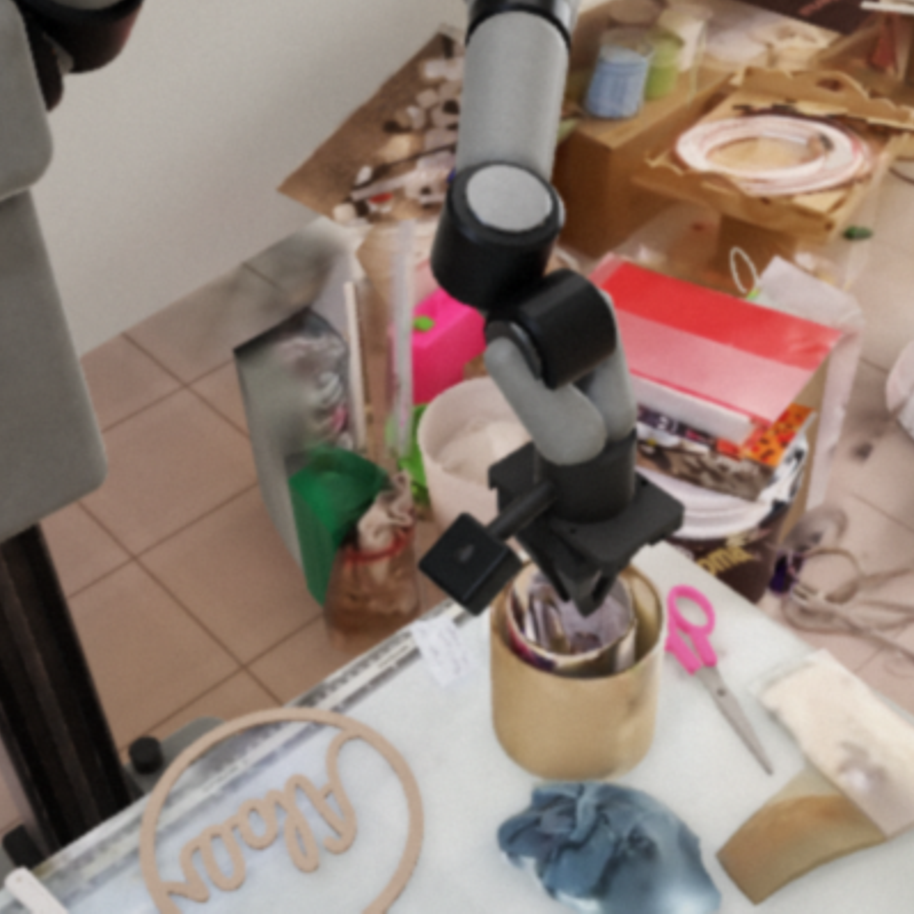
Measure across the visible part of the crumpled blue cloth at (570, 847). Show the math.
True span ≈ 12.2 cm
Edge pixels: (499, 847), (698, 847)
Span in pixels = 698 - 499 = 199 px
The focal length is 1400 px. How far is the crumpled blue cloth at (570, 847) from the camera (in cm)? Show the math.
Distance = focal length · true span / span in pixels = 1400 · 12.2 / 199 = 85.8 cm
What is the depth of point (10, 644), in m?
1.268
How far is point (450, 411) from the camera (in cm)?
205.5
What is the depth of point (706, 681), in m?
0.965
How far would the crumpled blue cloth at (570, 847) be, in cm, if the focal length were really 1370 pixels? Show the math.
Distance = focal length · true span / span in pixels = 1370 · 12.2 / 199 = 84.0 cm
